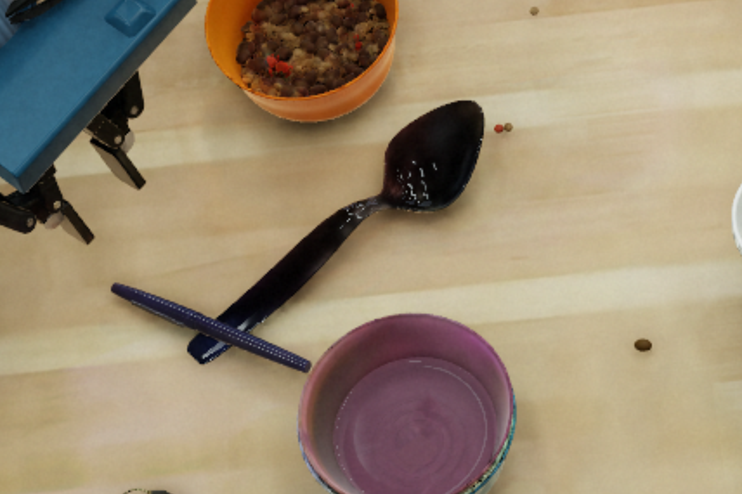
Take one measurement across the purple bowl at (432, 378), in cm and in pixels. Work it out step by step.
Real span ~ 12.0 cm
Edges: (331, 487), (481, 336)
Span in the image = sqrt((481 - 331)**2 + (487 - 336)**2) = 213 px
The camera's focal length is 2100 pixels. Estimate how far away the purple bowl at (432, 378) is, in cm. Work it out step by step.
Depth = focal length * real span / span in the image = 2100 * 12.0 / 213 = 118.3 cm
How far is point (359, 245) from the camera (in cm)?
128.0
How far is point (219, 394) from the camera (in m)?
1.25
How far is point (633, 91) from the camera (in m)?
1.31
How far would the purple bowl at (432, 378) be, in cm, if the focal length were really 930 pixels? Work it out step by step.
Depth = focal length * real span / span in the image = 930 * 12.0 / 213 = 52.4 cm
